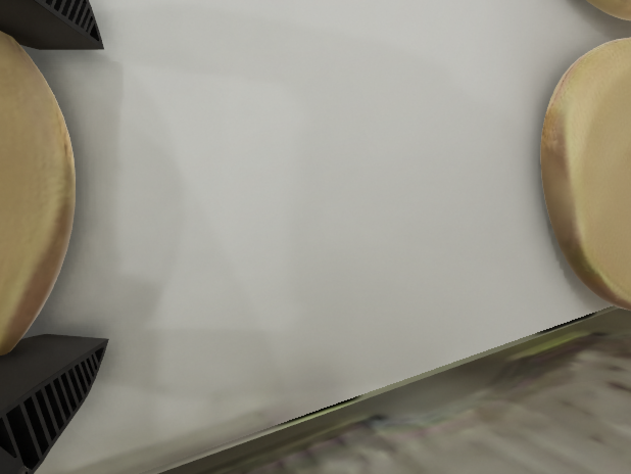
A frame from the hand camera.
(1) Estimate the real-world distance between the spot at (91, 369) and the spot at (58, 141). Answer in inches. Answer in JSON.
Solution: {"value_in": 2.8}
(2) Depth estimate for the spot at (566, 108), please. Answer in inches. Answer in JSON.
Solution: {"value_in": 8.8}
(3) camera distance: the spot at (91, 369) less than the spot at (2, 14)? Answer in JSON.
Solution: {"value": false}
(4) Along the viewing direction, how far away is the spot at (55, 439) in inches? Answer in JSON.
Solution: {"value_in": 5.0}
